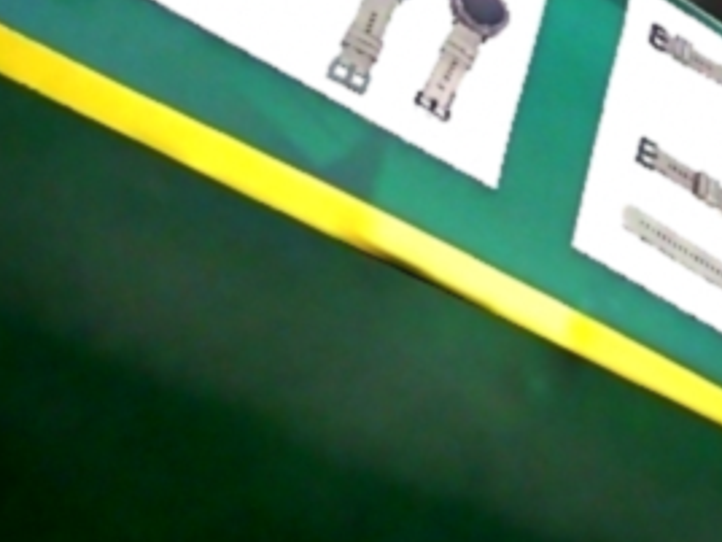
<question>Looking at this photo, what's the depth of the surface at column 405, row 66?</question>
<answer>59.5 centimeters</answer>
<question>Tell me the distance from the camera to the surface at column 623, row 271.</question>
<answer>60.0 centimeters</answer>
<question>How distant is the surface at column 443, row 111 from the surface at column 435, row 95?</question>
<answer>1.3 centimeters</answer>
